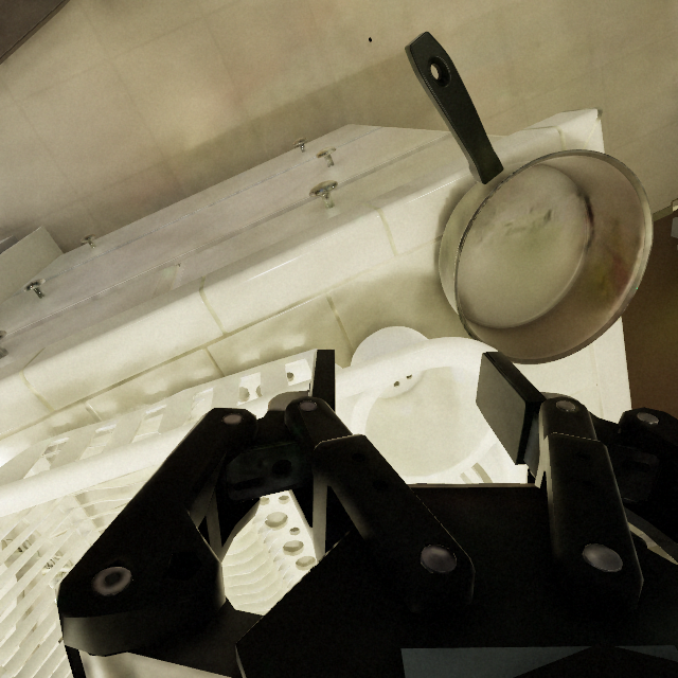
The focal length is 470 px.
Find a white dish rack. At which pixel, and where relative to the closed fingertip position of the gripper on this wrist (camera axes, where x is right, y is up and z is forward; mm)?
(87,470), offset (-178, -69, 118)

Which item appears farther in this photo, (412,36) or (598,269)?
(412,36)

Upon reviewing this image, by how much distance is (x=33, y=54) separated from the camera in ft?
3.321

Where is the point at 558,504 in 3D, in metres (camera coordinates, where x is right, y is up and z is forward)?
(0.039, -0.029, 0.083)

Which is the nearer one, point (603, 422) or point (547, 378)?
point (603, 422)

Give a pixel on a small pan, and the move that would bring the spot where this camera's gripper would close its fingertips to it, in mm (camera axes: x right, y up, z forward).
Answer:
(577, 215), offset (182, 118, 235)

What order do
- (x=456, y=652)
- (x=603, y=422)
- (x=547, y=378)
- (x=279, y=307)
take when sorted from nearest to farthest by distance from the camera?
(x=456, y=652) → (x=603, y=422) → (x=279, y=307) → (x=547, y=378)

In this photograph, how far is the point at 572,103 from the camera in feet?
4.201

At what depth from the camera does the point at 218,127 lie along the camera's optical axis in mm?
1139

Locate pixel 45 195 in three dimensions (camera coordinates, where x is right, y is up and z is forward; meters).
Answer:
(-0.705, 0.344, 1.127)

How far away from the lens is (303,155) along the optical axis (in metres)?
0.926

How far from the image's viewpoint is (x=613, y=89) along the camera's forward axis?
4.222 ft

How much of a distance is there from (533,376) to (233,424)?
42.3 cm

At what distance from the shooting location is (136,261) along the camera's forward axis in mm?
659

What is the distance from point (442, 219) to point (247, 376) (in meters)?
0.205

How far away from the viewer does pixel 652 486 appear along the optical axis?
4.57 inches

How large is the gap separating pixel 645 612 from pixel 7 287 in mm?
1060

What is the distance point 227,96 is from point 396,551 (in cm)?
123.8

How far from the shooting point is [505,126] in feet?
4.172
